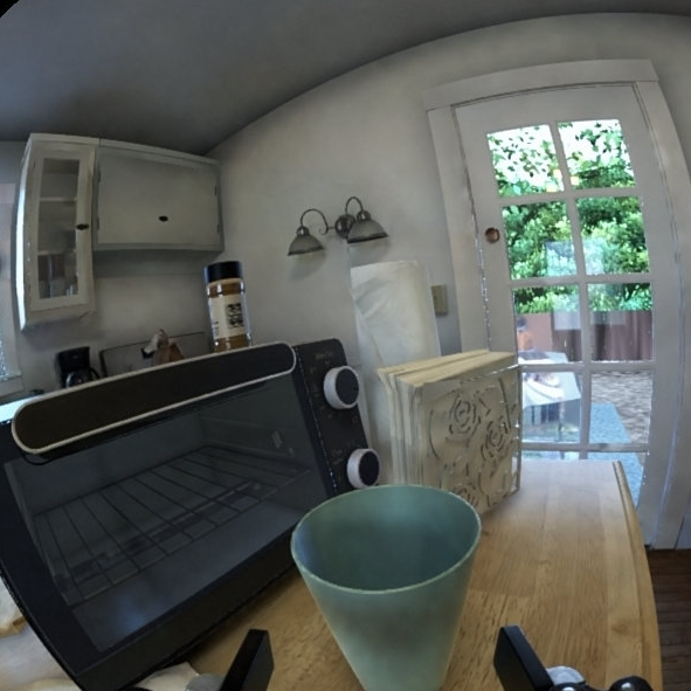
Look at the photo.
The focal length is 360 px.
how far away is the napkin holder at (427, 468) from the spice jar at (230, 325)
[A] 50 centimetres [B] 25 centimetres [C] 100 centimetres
B
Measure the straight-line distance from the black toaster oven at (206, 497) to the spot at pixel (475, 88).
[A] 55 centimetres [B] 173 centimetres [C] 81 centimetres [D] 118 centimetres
B
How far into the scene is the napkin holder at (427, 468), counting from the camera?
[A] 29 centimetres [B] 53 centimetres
A
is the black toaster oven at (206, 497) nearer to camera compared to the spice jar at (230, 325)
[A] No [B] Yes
B
